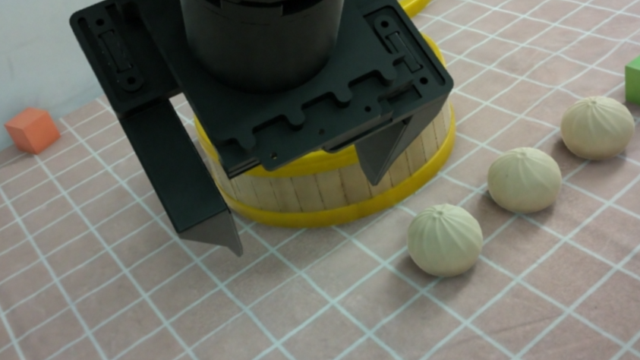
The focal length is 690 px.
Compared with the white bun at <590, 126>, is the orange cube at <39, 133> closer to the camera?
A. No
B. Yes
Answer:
A
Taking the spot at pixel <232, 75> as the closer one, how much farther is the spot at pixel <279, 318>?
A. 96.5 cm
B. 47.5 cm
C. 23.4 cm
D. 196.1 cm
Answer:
C
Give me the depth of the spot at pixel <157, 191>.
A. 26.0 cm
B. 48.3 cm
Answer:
A
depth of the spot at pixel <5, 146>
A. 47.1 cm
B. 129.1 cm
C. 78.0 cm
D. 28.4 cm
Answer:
C
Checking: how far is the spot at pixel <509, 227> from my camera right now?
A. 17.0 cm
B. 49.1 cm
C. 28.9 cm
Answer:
B
